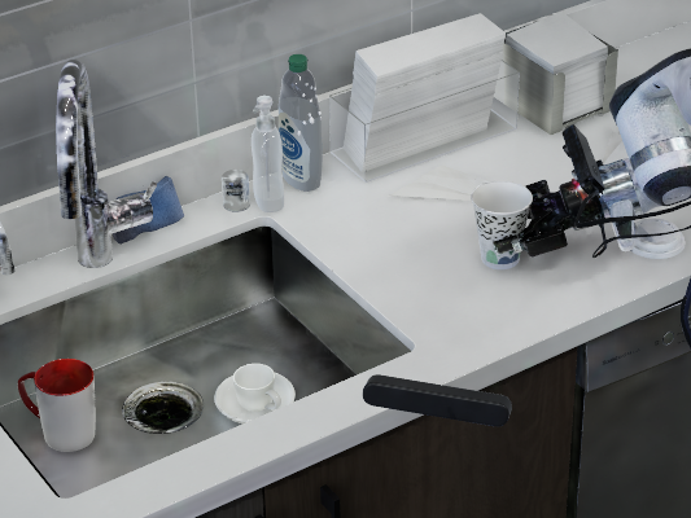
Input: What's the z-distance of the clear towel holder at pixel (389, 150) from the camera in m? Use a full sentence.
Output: From where the picture was taken, the clear towel holder at pixel (389, 150) is about 3.08 meters away.
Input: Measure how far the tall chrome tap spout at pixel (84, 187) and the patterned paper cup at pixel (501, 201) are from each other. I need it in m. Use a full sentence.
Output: Taking depth into account, the tall chrome tap spout at pixel (84, 187) and the patterned paper cup at pixel (501, 201) are 0.62 meters apart.
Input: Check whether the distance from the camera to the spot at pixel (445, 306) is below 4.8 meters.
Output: Yes
